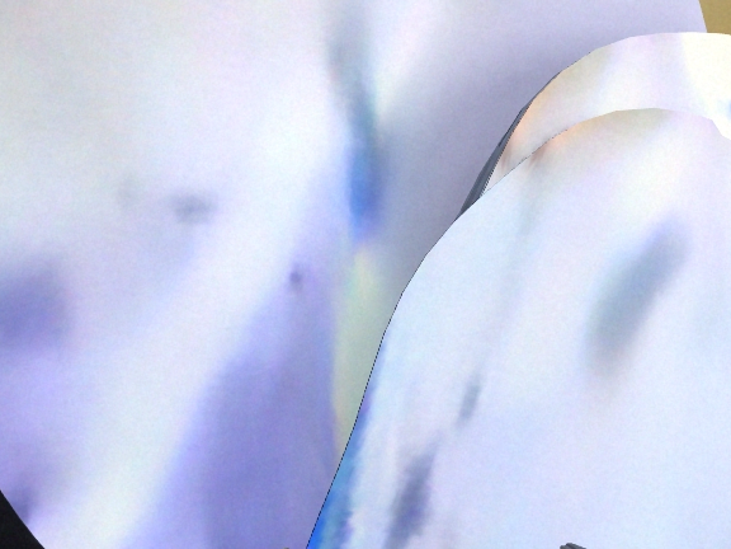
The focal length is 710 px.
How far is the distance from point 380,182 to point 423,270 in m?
0.07

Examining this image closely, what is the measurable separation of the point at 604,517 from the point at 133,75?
0.22m

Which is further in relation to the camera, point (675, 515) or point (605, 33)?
point (605, 33)

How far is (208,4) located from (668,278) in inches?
7.80

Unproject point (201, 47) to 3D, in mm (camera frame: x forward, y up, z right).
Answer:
(254, 80, -58)

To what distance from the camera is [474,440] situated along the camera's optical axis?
0.711ft

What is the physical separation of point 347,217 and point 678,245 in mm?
129

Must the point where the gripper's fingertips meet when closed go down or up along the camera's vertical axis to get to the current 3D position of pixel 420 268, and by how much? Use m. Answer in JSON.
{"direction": "up", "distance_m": 0.065}

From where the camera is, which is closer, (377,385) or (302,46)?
(377,385)

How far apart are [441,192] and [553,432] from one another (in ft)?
0.35

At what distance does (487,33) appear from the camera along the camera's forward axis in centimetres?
31.2

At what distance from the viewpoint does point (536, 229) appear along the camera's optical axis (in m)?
0.24

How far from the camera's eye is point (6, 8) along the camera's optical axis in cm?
23.1

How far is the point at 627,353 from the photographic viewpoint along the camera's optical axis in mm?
249

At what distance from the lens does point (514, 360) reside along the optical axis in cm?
22.8

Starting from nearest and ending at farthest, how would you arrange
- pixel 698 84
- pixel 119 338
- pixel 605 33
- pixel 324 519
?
pixel 324 519 < pixel 119 338 < pixel 698 84 < pixel 605 33

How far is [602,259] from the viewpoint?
9.91 inches

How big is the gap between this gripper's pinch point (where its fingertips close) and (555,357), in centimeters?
10.2

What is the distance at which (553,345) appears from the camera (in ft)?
0.77

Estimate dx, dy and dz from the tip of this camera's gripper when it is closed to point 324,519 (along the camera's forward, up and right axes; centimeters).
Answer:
(4.1, -0.4, -2.5)

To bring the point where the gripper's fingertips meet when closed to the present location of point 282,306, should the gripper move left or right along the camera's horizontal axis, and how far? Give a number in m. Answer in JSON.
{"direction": "left", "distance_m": 0.043}

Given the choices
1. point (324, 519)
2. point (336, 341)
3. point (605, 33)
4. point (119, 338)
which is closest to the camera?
point (324, 519)

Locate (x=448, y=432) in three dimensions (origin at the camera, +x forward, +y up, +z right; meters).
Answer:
(0.214, -0.048, 0.025)

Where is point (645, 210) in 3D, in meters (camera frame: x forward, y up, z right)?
(0.265, 0.025, 0.107)

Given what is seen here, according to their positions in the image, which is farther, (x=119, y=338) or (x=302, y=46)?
(x=302, y=46)

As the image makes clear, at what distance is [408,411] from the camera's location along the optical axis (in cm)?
20.9

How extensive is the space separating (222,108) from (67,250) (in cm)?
7.2
